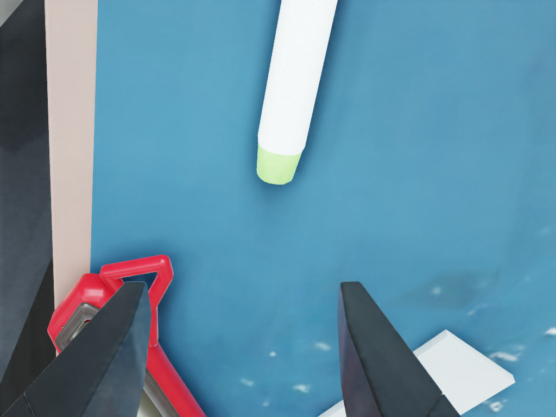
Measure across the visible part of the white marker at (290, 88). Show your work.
Actual size ≈ 1.1 cm
Endpoints: (267, 83), (316, 94)
Apparent size = √((316 − 267)² + (94 − 83)²) = 50 px
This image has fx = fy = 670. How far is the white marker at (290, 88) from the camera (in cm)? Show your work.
Depth = focal length × actual size ÷ apparent size = 670 × 1.1 ÷ 50 = 14.7 cm
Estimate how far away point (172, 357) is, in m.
0.218
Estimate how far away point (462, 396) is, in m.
0.225
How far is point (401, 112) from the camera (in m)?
0.164
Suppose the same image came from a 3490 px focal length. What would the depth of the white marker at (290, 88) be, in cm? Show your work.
Depth = focal length × actual size ÷ apparent size = 3490 × 1.1 ÷ 50 = 76.8 cm
